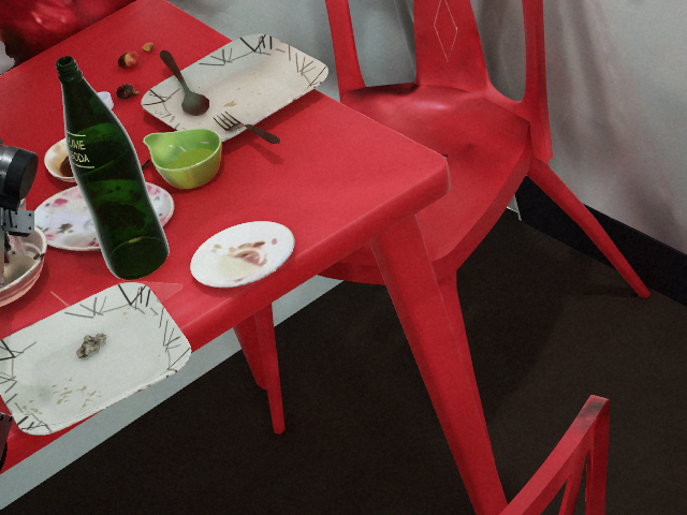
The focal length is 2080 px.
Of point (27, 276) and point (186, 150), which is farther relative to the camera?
point (186, 150)

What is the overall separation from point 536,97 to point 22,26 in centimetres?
74.9

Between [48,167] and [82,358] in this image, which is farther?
[48,167]

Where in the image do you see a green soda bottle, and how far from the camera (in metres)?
(100,158), 2.374 metres

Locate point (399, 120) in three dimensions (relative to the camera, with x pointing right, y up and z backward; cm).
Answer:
(8.6, 20.9, -317.5)

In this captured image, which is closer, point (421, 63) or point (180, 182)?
point (180, 182)

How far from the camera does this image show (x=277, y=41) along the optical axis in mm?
2803

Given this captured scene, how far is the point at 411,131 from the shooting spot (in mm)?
3143

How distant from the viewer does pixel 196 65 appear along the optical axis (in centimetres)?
281.0

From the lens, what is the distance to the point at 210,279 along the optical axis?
241.8 centimetres

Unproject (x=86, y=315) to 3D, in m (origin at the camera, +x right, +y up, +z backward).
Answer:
(-0.299, -0.068, -2.412)

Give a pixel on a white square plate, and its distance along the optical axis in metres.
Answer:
(125,313), 2.407 metres

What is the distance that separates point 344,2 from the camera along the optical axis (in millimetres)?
3194

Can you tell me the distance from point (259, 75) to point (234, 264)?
0.426 m

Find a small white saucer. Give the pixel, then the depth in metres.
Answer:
[256,248], 2.456 metres

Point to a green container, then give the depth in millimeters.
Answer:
[181,153], 2645 millimeters

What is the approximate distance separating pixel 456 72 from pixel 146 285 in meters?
0.912

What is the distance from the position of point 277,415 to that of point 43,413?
1.019 m

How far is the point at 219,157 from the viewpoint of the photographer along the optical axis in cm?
259.7

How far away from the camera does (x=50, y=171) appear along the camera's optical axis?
2690mm

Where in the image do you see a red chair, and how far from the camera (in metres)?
[565, 459], 1.885 metres

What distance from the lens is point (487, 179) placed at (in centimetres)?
297.6
